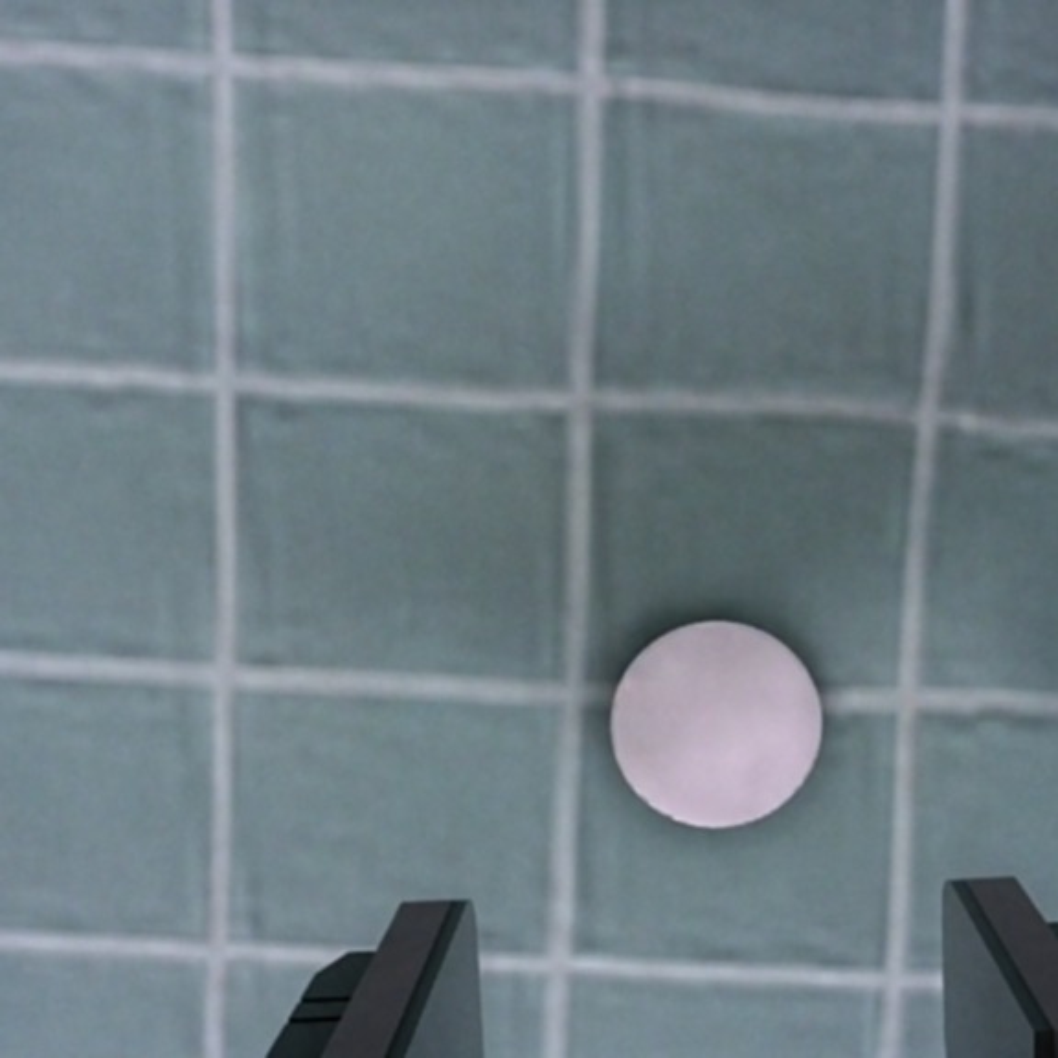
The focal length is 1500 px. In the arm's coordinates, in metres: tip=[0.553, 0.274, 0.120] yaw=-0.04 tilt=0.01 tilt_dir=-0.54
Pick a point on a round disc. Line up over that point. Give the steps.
Round disc: pixel (741, 695)
Spot straight below the gripper: (698, 820)
Error right in the picture ≈ 0.006 m
Error up in the picture ≈ 0.017 m
Picture right, in the arm's axes = (cos(yaw), sin(yaw)) = (cos(-0.04), sin(-0.04)) = (0.999, -0.040)
Picture up, in the arm's axes = (-sin(yaw), cos(yaw)) = (0.040, 0.999)
Move = error right × picture right + error up × picture up = 0.006 × (0.999, -0.040) + 0.017 × (0.040, 0.999) = (0.007, 0.017) m
Goal = tip + move = (0.553, 0.274) + (0.007, 0.017) = (0.560, 0.291) m
Length of the move = √(0.007² + 0.017²) = 0.018 m
Already lined up (within 0.02 m)? 0.018 < 0.02, so yes
